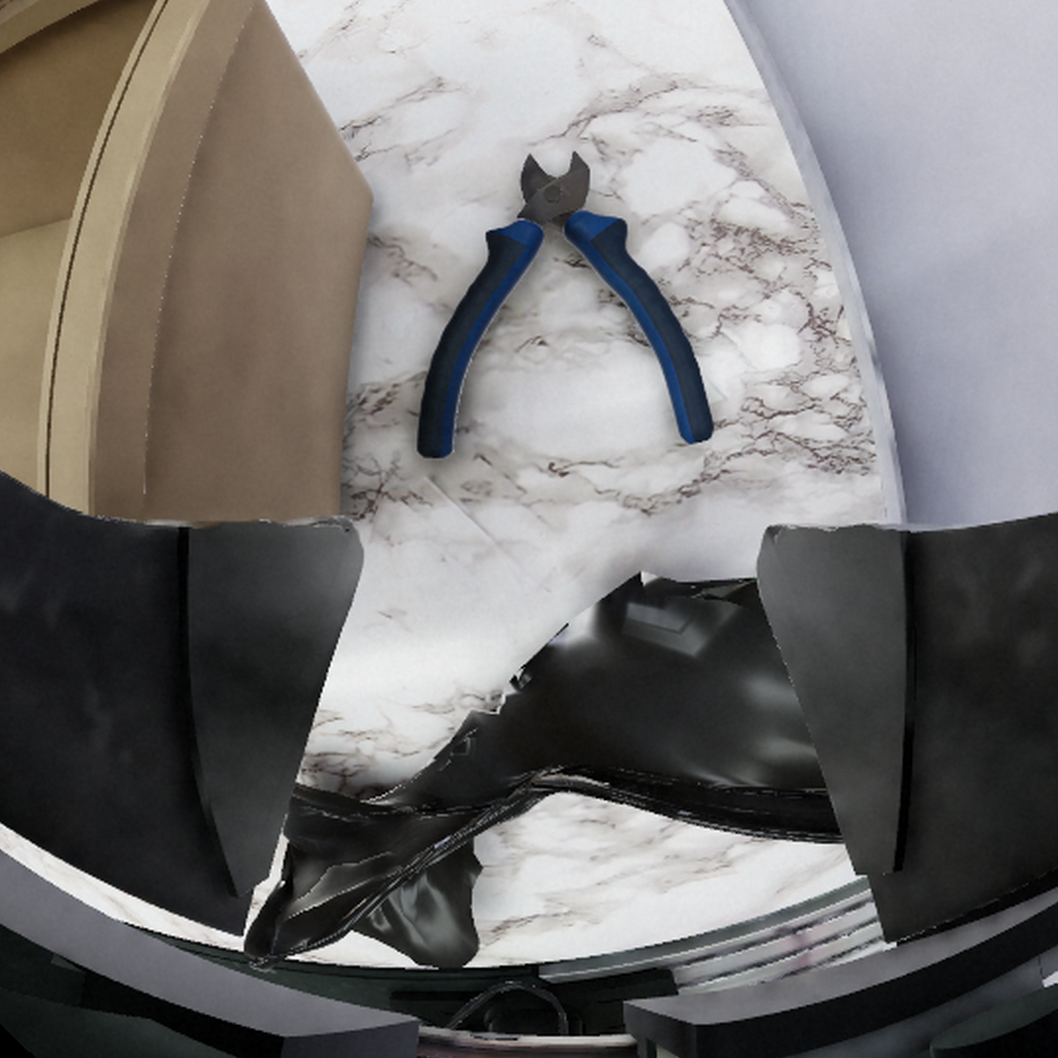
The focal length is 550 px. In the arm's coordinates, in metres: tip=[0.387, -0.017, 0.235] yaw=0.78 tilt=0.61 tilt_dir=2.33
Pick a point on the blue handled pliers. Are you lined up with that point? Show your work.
Blue handled pliers: pixel (545, 203)
Going straight down, the gripper lands at: (558, 478)
Offset right in the picture ≈ -0.005 m
Offset up in the picture ≈ 0.123 m
Picture right, in the arm's axes = (cos(yaw), sin(yaw)) = (cos(0.78), sin(0.78)) = (0.711, 0.703)
Picture up, in the arm's axes = (-sin(yaw), cos(yaw)) = (-0.703, 0.711)
Move = offset right × picture right + offset up × picture up = -0.005 × (0.711, 0.703) + 0.123 × (-0.703, 0.711) = (-0.090, 0.084) m
Target = tip + move = (0.387, -0.017) + (-0.090, 0.084) = (0.297, 0.067) m
Length of the move = √((-0.090)² + 0.084²) = 0.123 m
Lined up (within 0.02 m)? 0.123 ≥ 0.02, so no
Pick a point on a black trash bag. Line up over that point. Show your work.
Black trash bag: pixel (677, 653)
Going straight down, the gripper lands at: (558, 478)
Offset right in the picture ≈ 0.042 m
Offset up in the picture ≈ -0.060 m
Picture right, in the arm's axes = (cos(yaw), sin(yaw)) = (cos(0.78), sin(0.78)) = (0.711, 0.703)
Picture up, in the arm's axes = (-sin(yaw), cos(yaw)) = (-0.703, 0.711)
Move = offset right × picture right + offset up × picture up = 0.042 × (0.711, 0.703) + (-0.060) × (-0.703, 0.711) = (0.072, -0.013) m
Target = tip + move = (0.387, -0.017) + (0.072, -0.013) = (0.459, -0.030) m
Length of the move = √(0.072² + (-0.013)²) = 0.073 m
Lined up to begin with (within 0.02 m)? 0.073 ≥ 0.02, so no
